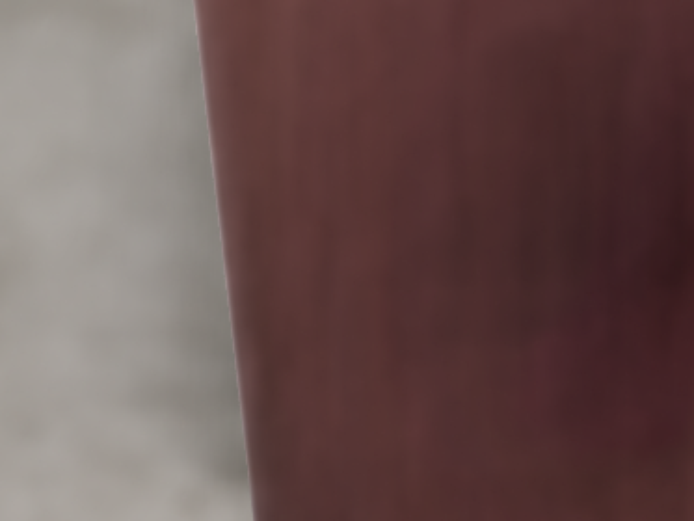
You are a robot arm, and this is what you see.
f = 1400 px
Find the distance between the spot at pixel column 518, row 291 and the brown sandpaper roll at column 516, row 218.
0.7 centimetres
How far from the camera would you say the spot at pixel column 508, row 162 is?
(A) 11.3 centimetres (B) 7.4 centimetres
A
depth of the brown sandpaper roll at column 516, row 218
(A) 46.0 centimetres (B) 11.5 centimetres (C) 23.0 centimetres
B
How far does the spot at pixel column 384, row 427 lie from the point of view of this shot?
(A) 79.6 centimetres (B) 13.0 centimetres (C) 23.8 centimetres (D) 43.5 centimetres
B
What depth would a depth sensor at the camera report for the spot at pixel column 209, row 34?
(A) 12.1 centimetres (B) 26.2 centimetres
A
